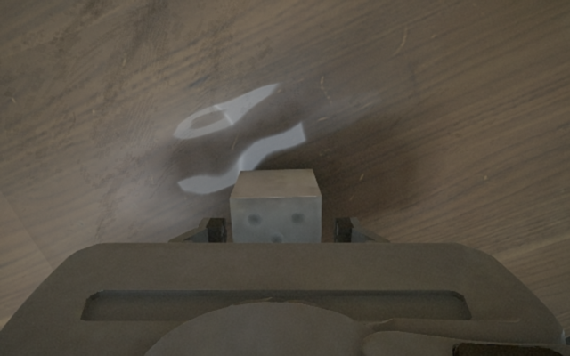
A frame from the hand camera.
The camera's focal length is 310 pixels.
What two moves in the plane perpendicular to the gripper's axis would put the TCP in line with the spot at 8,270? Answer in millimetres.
To center the spot at 8,270 on the tool axis, the gripper moves 224 mm to the left and 55 mm down.
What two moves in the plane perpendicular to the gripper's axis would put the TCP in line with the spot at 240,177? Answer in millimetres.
To center the spot at 240,177 on the tool axis, the gripper moves 27 mm to the left and 31 mm up.
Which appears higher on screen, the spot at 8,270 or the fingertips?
In the image, the fingertips appear higher than the spot at 8,270.
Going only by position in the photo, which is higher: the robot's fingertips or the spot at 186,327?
In the photo, the robot's fingertips appear higher than the spot at 186,327.
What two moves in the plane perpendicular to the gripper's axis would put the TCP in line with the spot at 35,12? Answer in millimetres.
To center the spot at 35,12 on the tool axis, the gripper moves 153 mm to the left and 134 mm up.
